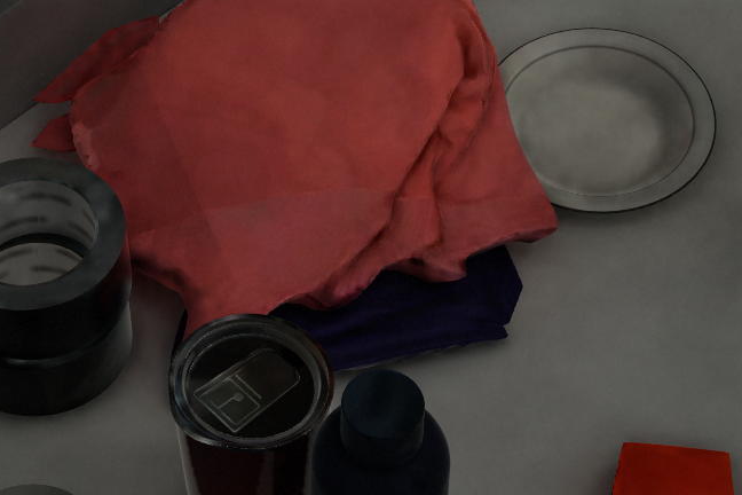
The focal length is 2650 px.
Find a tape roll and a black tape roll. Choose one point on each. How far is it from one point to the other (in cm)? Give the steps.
Tape roll: pixel (50, 322), depth ≈ 153.0 cm
Black tape roll: pixel (25, 378), depth ≈ 156.0 cm
Difference in the image plane ≈ 3.8 cm
Depth difference = 156.0 − 153.0 = 3.0 cm
Distance = √(difference in the image plane² + depth difference²) = √(3.8² + 3.0²) = 4.8 cm
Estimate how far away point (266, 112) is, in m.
1.657
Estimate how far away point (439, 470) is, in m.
1.358
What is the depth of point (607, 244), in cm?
167.5
